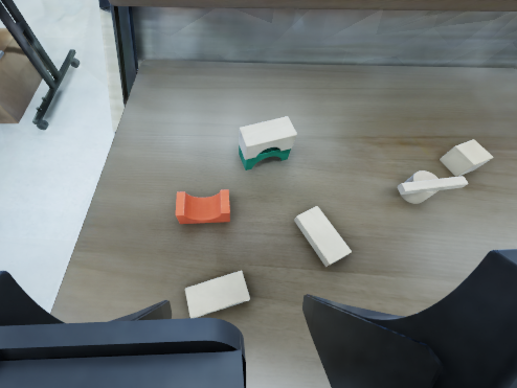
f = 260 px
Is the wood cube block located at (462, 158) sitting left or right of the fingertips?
right

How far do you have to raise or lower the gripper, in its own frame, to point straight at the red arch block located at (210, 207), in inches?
down 1.4 in

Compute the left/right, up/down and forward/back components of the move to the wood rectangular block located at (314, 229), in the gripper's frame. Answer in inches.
right 3.7 in; down 1.8 in; forward 5.2 in

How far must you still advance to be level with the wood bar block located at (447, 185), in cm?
approximately 14.6 cm

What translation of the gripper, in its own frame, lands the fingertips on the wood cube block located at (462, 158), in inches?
right 11.2 in; up 0.6 in; forward 7.5 in

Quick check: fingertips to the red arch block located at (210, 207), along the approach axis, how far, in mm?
approximately 161 mm

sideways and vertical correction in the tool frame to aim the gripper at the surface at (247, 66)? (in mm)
right 38 mm; up 110 mm

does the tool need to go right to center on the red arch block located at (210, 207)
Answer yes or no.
no

